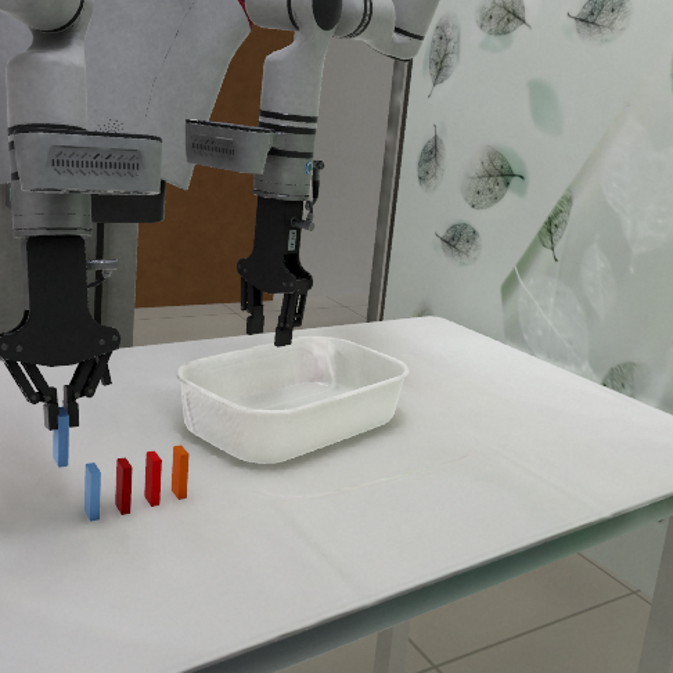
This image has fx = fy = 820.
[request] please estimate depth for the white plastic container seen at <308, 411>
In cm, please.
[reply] about 79.9 cm
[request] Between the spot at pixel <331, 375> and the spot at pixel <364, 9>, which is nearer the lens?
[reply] the spot at pixel <364, 9>
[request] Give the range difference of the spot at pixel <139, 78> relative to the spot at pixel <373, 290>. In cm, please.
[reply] about -85.2 cm
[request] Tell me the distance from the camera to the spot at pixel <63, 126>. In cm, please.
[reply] about 61.6 cm
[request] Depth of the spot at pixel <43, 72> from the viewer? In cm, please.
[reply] about 60.8 cm
